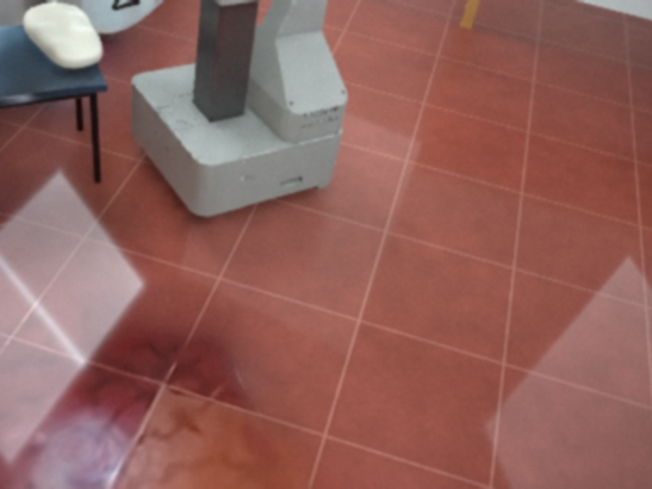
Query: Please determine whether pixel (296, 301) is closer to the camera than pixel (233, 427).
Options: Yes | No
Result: No
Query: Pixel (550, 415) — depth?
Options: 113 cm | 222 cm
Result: 222 cm
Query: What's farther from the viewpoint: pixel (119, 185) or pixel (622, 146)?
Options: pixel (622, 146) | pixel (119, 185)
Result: pixel (622, 146)
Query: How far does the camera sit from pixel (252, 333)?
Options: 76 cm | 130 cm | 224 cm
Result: 224 cm
